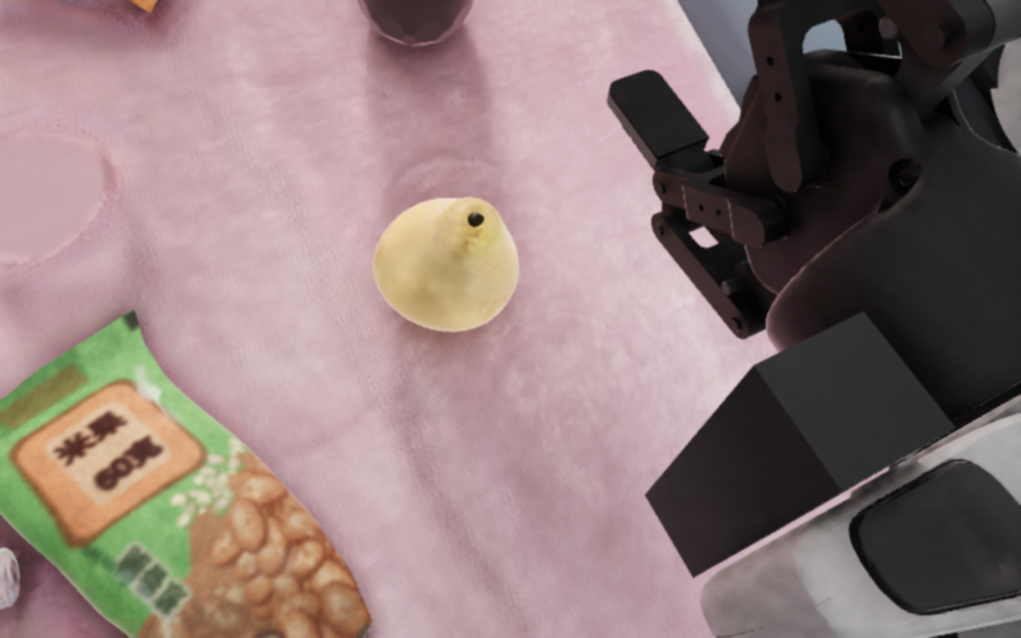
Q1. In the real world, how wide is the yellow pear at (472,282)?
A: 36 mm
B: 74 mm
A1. B: 74 mm

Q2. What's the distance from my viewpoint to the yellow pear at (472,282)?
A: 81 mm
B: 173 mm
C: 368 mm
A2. C: 368 mm

